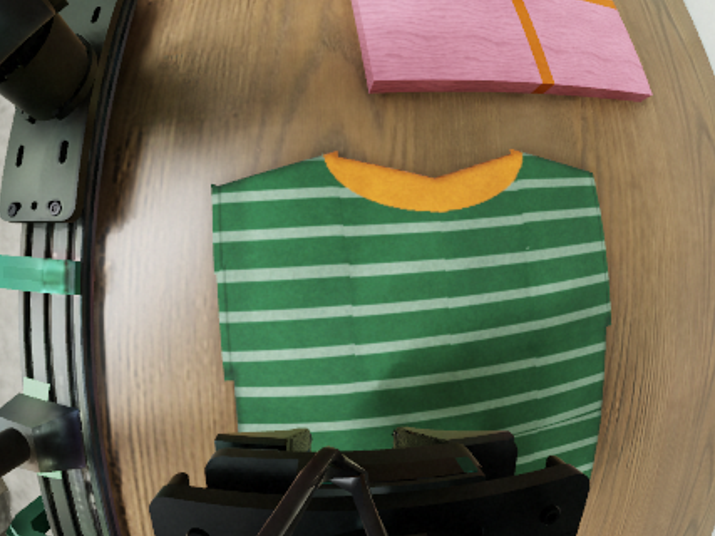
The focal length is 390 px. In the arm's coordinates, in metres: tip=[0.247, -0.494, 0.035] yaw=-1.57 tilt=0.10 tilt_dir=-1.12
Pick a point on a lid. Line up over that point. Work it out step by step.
Lid: at (506, 12)
Spot straight below the gripper: (335, 396)
Offset right in the picture ≈ 0.152 m
Offset up in the picture ≈ 0.300 m
Picture right, in the arm's axes = (cos(yaw), sin(yaw)) = (cos(-1.57), sin(-1.57)) = (0.001, -1.000)
Picture up, in the arm's axes = (-sin(yaw), cos(yaw)) = (1.000, 0.001)
Move = offset right * picture right + offset up * picture up = 0.152 * (0.001, -1.000) + 0.300 * (1.000, 0.001) = (0.300, -0.152) m
Goal = tip + move = (0.247, -0.494) + (0.300, -0.152) = (0.547, -0.646) m
Length of the move = sqrt(0.300^2 + (-0.152)^2) = 0.336 m
Lined up already (within 0.02 m)? 0.336 >= 0.02, so no
